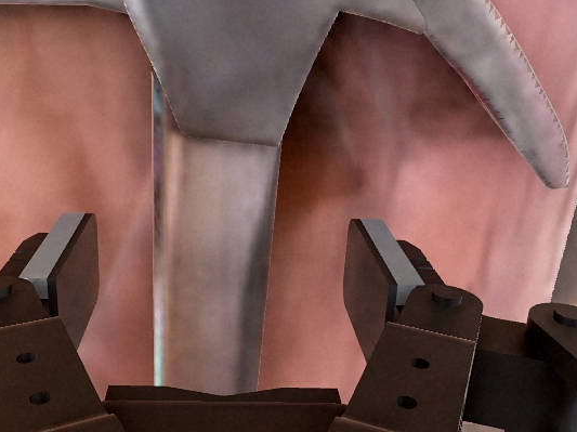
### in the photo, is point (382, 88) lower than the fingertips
No.

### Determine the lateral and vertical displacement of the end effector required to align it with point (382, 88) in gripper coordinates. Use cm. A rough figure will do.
4 cm right and 4 cm up.

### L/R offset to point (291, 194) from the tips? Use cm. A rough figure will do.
2 cm right.

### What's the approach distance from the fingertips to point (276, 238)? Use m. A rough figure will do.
0.02 m.

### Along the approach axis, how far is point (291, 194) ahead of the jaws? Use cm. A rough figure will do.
2 cm.

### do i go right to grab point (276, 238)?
Yes.

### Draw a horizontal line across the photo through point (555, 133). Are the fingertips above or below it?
Below.

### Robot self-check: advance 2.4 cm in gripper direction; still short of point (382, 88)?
No.

